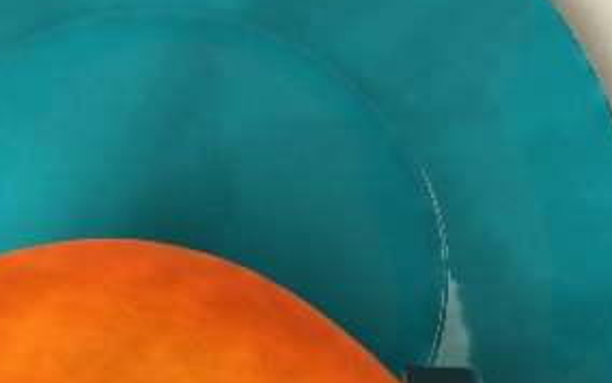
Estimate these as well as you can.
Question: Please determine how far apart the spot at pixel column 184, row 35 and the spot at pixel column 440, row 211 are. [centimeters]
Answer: 3 centimetres

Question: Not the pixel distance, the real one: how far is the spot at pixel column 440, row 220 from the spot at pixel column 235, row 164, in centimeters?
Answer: 2 centimetres

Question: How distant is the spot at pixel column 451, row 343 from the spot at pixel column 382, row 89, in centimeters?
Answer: 3 centimetres

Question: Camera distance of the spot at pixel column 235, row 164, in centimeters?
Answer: 15 centimetres

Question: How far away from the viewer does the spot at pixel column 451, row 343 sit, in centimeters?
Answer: 16 centimetres

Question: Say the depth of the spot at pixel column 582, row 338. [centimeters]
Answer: 15 centimetres

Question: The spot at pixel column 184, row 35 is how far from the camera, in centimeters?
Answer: 15 centimetres

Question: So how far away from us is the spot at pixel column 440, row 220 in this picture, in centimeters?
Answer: 15 centimetres

